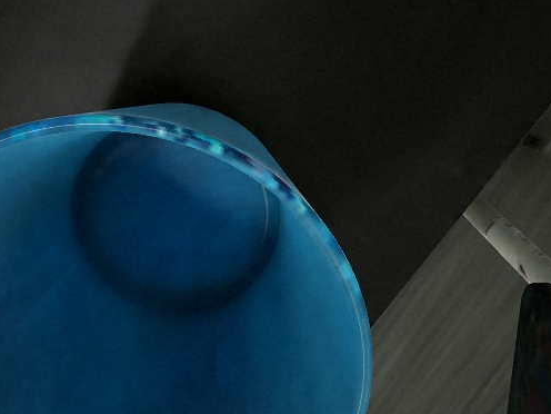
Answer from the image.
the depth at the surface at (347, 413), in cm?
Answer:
Approximately 10.6 cm
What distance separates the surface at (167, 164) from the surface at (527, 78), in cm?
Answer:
Approximately 9.4 cm
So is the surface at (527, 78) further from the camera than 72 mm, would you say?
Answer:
Yes
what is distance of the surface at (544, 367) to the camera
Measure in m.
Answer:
Approximately 0.072 m
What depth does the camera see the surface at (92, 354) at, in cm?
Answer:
Approximately 15.6 cm
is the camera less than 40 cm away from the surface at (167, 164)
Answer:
Yes
